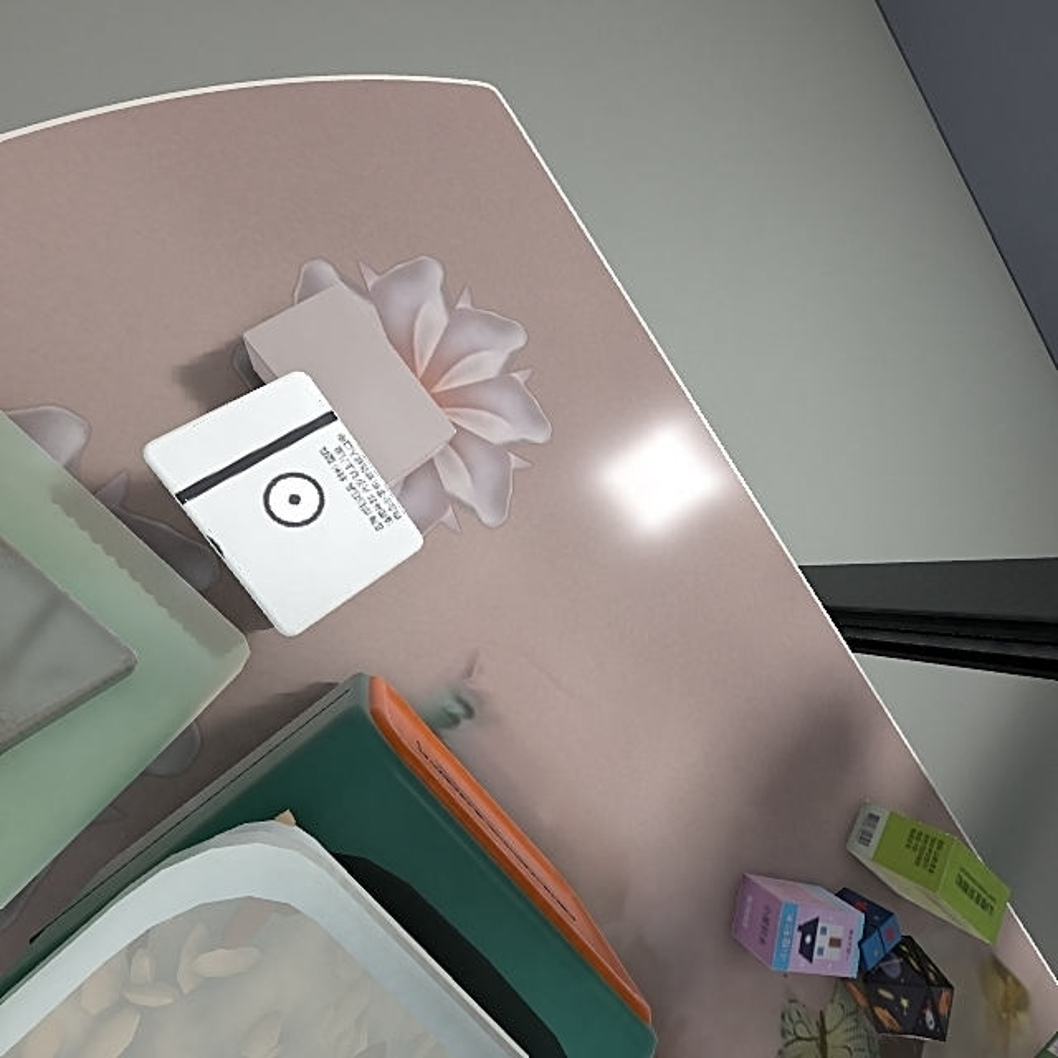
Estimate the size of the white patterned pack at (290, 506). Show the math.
True size: about 7.9 cm
Endpoints: (220, 407), (353, 596)
Size in pixels = sqrt((353 - 220)^2 + (596 - 407)^2) = 231 px
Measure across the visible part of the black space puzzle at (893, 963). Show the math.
True size: about 6.6 cm
Endpoints: (853, 997), (919, 943)
Size in pixels = sqrt((919 - 853)^2 + (997 - 943)^2) = 85 px
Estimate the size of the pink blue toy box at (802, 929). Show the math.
True size: about 9.1 cm
Endpoints: (734, 917), (859, 939)
Size in pixels = sqrt((859 - 734)^2 + (939 - 917)^2) = 127 px
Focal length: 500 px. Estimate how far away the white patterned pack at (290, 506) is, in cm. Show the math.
Depth = focal length * true size / size in pixels = 500 * 7.9 / 231 = 17.1 cm
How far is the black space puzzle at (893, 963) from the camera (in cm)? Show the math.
Depth = focal length * true size / size in pixels = 500 * 6.6 / 85 = 38.8 cm
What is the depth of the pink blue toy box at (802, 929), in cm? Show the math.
Depth = focal length * true size / size in pixels = 500 * 9.1 / 127 = 35.8 cm
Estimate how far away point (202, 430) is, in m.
0.170
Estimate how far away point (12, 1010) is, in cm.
7.9
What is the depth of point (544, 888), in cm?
23.4
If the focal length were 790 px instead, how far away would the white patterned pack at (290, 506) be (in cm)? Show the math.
Depth = focal length * true size / size in pixels = 790 * 7.9 / 231 = 27.0 cm
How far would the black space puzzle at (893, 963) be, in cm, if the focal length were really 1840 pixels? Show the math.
Depth = focal length * true size / size in pixels = 1840 * 6.6 / 85 = 142.9 cm
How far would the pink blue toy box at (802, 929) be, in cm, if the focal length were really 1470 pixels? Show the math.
Depth = focal length * true size / size in pixels = 1470 * 9.1 / 127 = 105.3 cm
